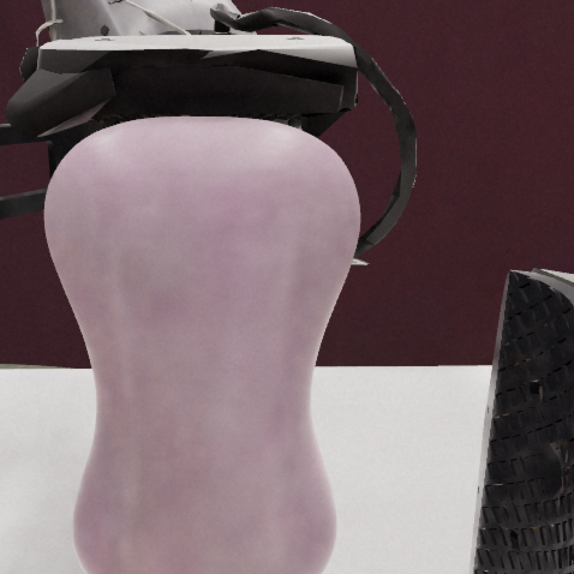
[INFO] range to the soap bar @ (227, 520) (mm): 108
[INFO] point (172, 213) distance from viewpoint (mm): 87
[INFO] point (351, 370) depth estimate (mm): 544
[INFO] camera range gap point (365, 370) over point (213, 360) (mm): 449
